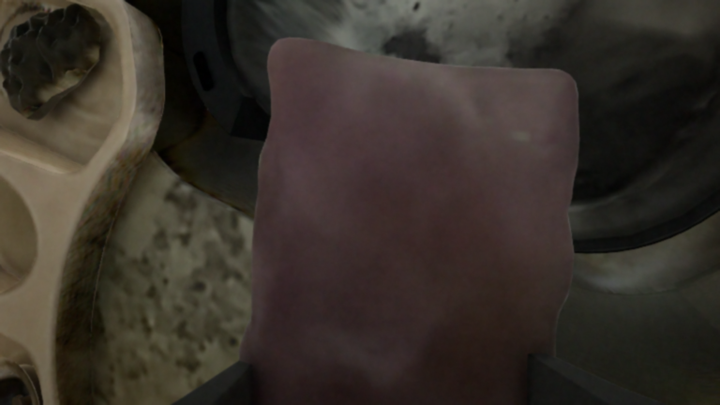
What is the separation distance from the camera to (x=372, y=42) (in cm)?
31.8

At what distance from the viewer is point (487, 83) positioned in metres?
0.087

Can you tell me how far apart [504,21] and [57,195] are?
0.866 ft

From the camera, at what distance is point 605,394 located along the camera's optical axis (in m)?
0.071

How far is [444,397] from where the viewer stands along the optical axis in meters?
0.096

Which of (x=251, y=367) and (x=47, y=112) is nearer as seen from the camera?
(x=251, y=367)

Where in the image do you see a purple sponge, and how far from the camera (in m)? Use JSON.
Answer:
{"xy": [379, 201], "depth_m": 0.090}

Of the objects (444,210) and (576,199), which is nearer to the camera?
(444,210)

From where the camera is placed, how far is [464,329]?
9.4 centimetres

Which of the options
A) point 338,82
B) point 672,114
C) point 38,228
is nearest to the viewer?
point 338,82

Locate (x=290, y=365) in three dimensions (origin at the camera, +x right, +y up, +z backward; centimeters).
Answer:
(-1.5, -3.4, -9.5)

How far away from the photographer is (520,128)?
3.45 inches

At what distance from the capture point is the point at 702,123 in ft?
0.707

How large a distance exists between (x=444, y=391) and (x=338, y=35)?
0.837 ft

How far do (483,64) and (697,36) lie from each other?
0.373 ft

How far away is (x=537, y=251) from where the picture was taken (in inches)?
3.56

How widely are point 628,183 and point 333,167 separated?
22.4 cm

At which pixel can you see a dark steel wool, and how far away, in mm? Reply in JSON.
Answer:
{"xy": [43, 70], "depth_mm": 209}

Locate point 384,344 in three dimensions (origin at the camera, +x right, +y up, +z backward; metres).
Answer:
(0.005, -0.029, -0.094)
